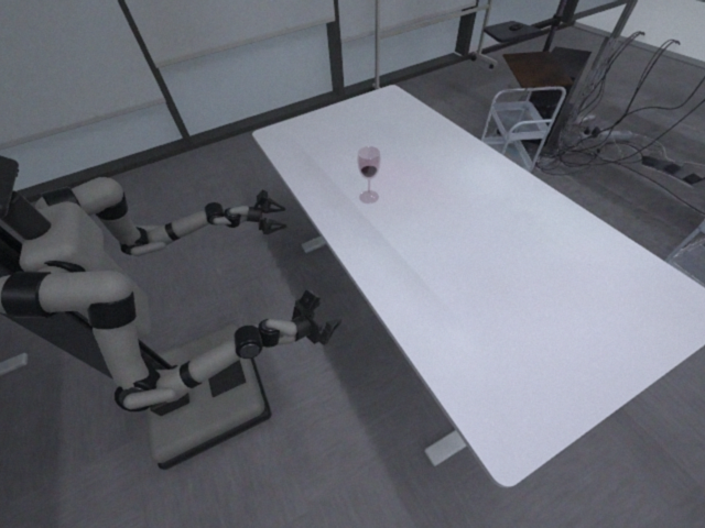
Depth reading at the wine glass at (366, 162)? Answer: ~3.7ft
How far into the scene is the spot at (353, 340), counting from the camera? Answer: ~5.8ft
The spot at (277, 199) or the spot at (492, 168): which one is nearer the camera? Answer: the spot at (492, 168)
